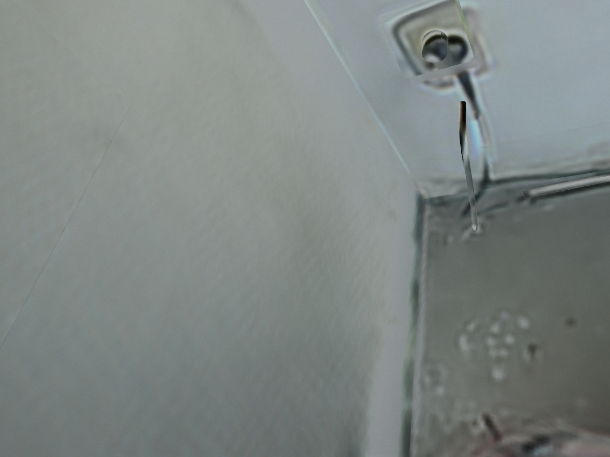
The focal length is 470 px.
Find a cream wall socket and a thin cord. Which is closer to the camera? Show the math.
Cream wall socket: pixel (448, 19), depth ≈ 47.2 cm
Thin cord: pixel (472, 205), depth ≈ 62.3 cm
Comparison: 47.2 < 62.3
Answer: cream wall socket
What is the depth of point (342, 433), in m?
0.437
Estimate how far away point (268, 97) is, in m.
0.413
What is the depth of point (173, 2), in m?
0.327
